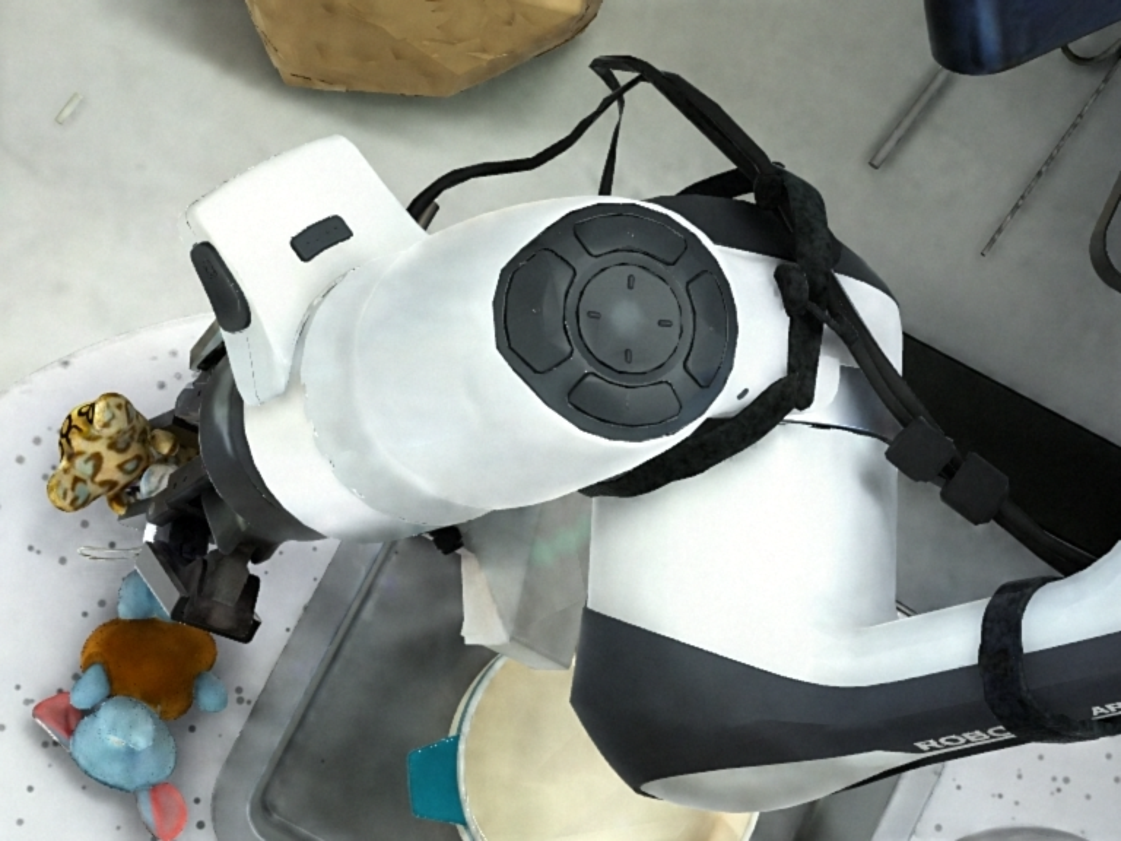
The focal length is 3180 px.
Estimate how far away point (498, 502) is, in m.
0.95
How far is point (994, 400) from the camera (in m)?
1.82
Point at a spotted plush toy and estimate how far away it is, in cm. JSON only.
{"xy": [114, 459], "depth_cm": 117.1}
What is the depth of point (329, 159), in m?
1.02
